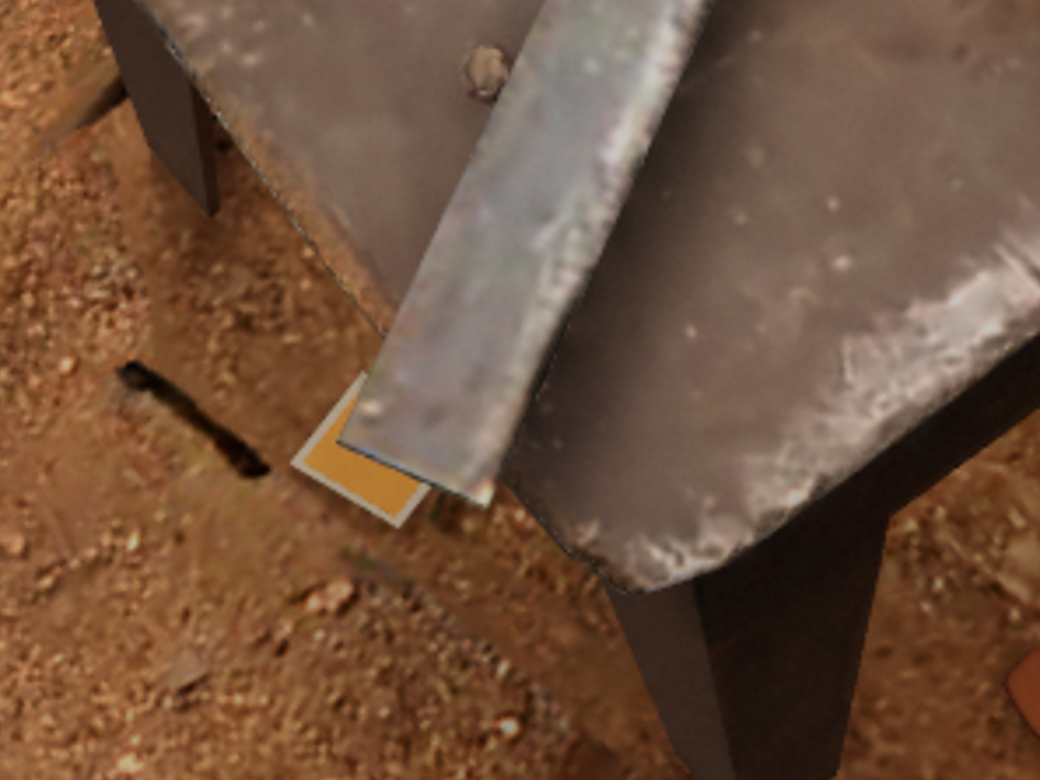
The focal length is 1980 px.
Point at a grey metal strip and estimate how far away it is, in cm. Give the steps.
Location: (586, 47)
Edges: (536, 15), (679, 79)
Apparent span = sqrt((679 - 536)^2 + (79 - 15)^2) = 157 px
Real span: about 1.9 cm
Depth = focal length * real span / apparent span = 1980 * 1.9 / 157 = 24.0 cm
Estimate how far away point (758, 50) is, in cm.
27.1
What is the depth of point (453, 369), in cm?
22.9
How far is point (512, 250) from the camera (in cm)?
23.2
